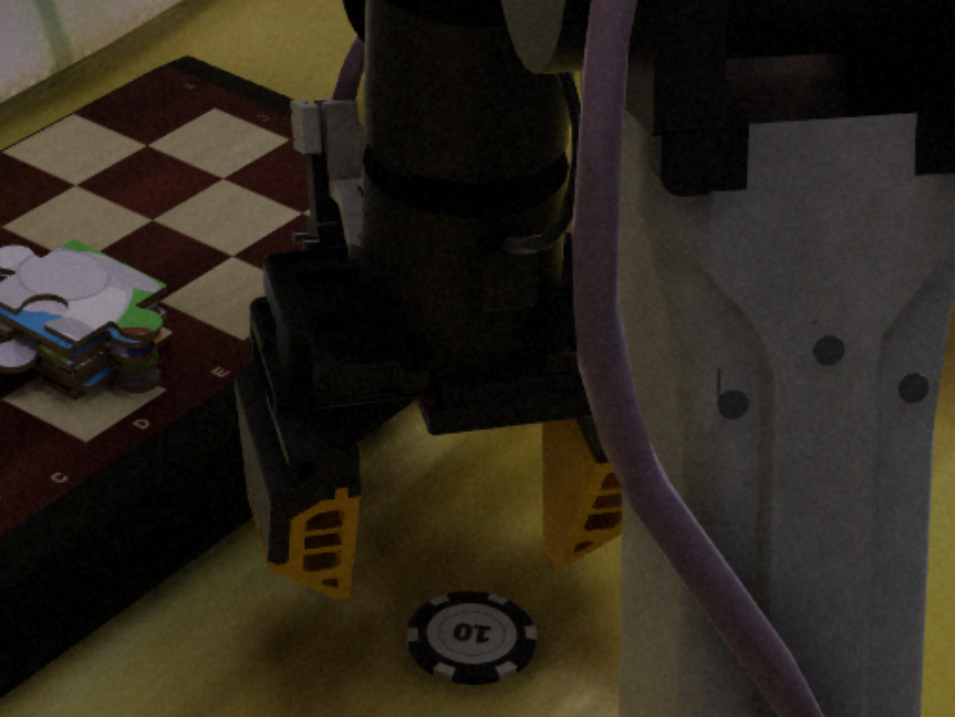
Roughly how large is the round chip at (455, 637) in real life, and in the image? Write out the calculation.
Physical span ~ 4.0 cm
Endpoints: (407, 637), (536, 637)
Span in the image = 536 - 407 = 129 px
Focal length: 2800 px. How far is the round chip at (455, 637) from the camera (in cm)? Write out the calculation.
Depth = focal length * physical span / span in the image = 2800 * 4.0 / 129 = 86.8 cm
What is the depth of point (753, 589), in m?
0.482
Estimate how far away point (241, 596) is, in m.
0.874
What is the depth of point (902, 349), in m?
0.475
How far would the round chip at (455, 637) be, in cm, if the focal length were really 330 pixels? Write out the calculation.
Depth = focal length * physical span / span in the image = 330 * 4.0 / 129 = 10.2 cm
